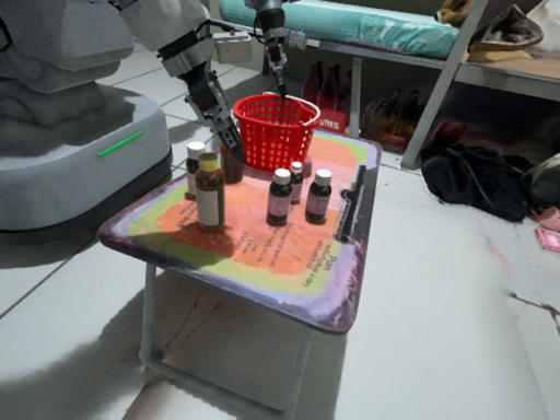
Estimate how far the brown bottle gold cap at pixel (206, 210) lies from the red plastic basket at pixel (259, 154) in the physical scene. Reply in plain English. Around 22.4 centimetres, point to point.
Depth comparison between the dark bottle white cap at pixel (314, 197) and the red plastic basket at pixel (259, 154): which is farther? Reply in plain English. Farther: the red plastic basket
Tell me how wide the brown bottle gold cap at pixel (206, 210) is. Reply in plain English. Around 4.7 centimetres, I'd say.
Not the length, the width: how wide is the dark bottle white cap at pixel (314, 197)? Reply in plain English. Best guess: 4.0 centimetres.
